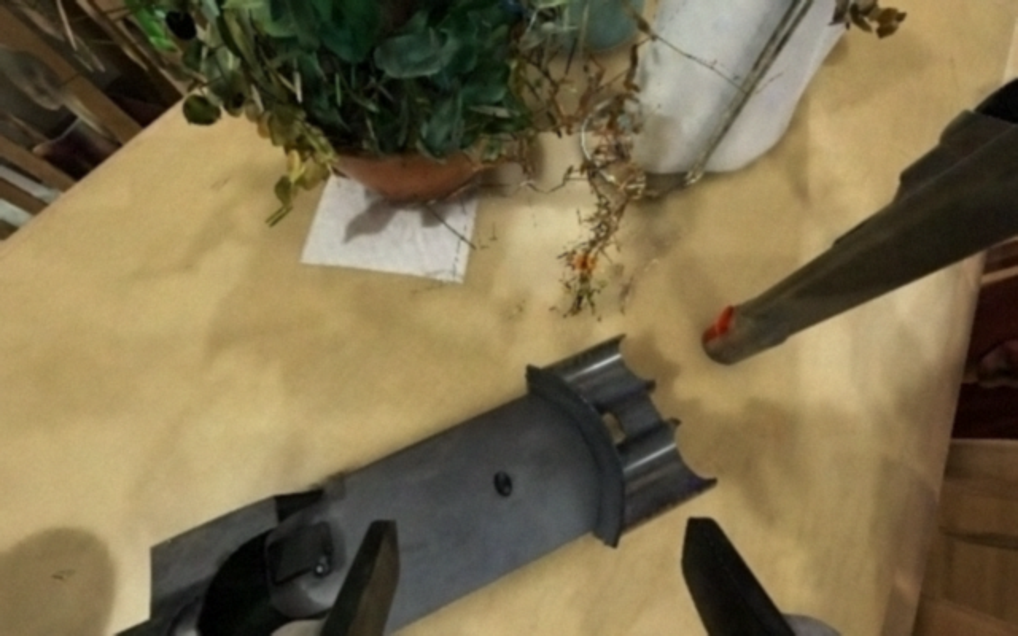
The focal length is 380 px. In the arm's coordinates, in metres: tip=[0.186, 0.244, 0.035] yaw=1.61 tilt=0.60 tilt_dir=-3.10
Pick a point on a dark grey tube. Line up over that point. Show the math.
Dark grey tube: pixel (948, 209)
Spot straight below the gripper: (524, 487)
Error right in the image ≈ 0.146 m
Error up in the image ≈ 0.099 m
Image right, in the arm's axes = (cos(yaw), sin(yaw)) = (cos(1.61), sin(1.61)) = (-0.039, 0.999)
Image up, in the arm's axes = (-sin(yaw), cos(yaw)) = (-0.999, -0.039)
Move = error right * image right + error up * image up = 0.146 * (-0.039, 0.999) + 0.099 * (-0.999, -0.039) = (-0.105, 0.142) m
Goal = tip + move = (0.186, 0.244) + (-0.105, 0.142) = (0.081, 0.386) m
Distance to move = sqrt((-0.105)^2 + 0.142^2) = 0.177 m
Lined up to begin with (within 0.02 m)? 0.177 >= 0.02, so no
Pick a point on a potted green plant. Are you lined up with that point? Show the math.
Potted green plant: pixel (398, 112)
Spot straight below the gripper: (524, 487)
Error right in the image ≈ -0.089 m
Error up in the image ≈ 0.254 m
Image right, in the arm's axes = (cos(yaw), sin(yaw)) = (cos(1.61), sin(1.61)) = (-0.039, 0.999)
Image up, in the arm's axes = (-sin(yaw), cos(yaw)) = (-0.999, -0.039)
Move = error right * image right + error up * image up = -0.089 * (-0.039, 0.999) + 0.254 * (-0.999, -0.039) = (-0.250, -0.099) m
Goal = tip + move = (0.186, 0.244) + (-0.250, -0.099) = (-0.064, 0.145) m
Distance to move = sqrt((-0.250)^2 + (-0.099)^2) = 0.269 m
Lined up (within 0.02 m)? 0.269 >= 0.02, so no
